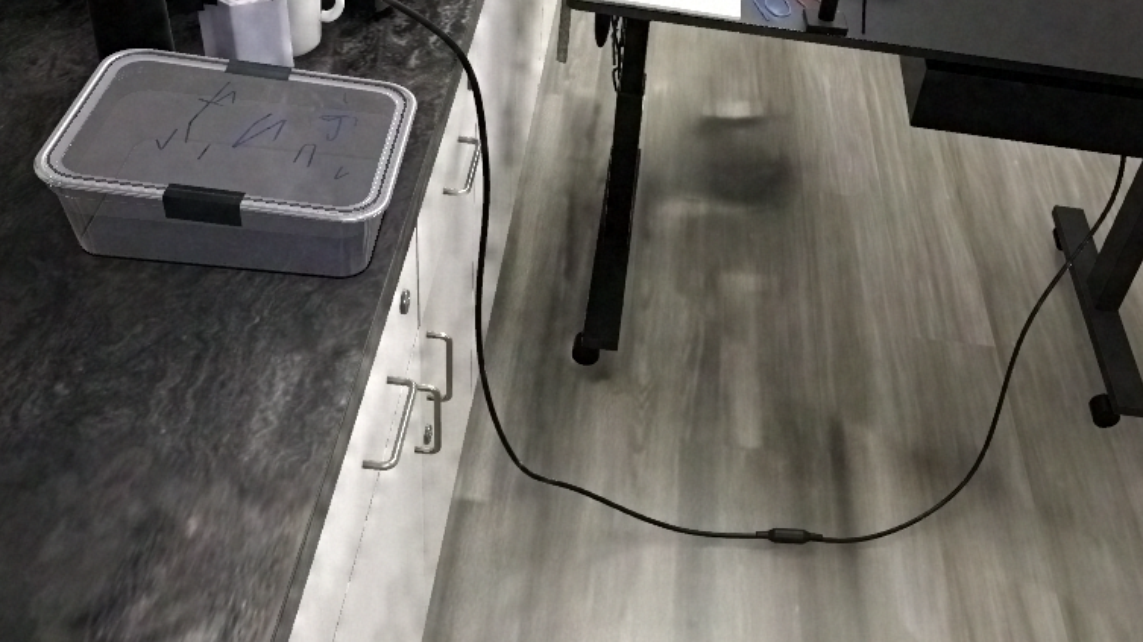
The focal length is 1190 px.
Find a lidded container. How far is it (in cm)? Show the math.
Position in the image: (316, 147)
Endpoints: (45, 143), (394, 186)
Apparent size = √((394 − 45)² + (186 − 143)²) = 352 px
True size ≈ 26.9 cm
Depth = focal length × true size ÷ apparent size = 1190 × 26.9 ÷ 352 = 90.9 cm
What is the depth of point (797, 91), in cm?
298.1
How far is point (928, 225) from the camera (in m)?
2.641
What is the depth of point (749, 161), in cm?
272.7
